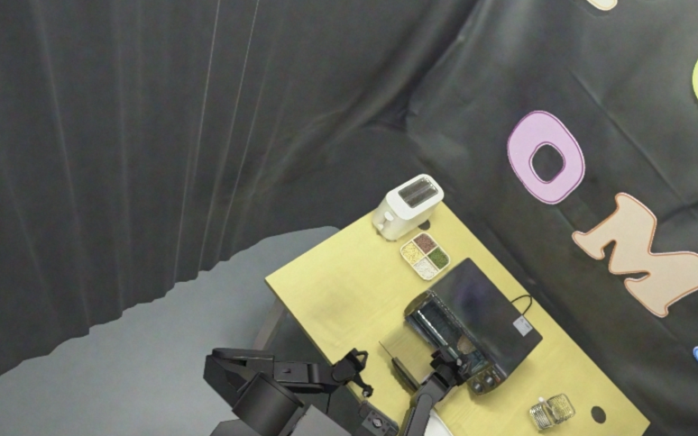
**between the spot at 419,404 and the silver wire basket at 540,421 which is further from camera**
The silver wire basket at 540,421.

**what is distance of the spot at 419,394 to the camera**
Approximately 162 cm.

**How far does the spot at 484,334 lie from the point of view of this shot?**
Approximately 174 cm.

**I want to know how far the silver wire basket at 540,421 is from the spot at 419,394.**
Approximately 53 cm.

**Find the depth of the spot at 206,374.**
Approximately 151 cm.

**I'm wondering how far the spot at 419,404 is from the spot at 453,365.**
Approximately 17 cm.

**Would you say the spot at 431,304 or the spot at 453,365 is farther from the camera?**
The spot at 431,304.

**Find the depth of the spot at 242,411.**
Approximately 115 cm.

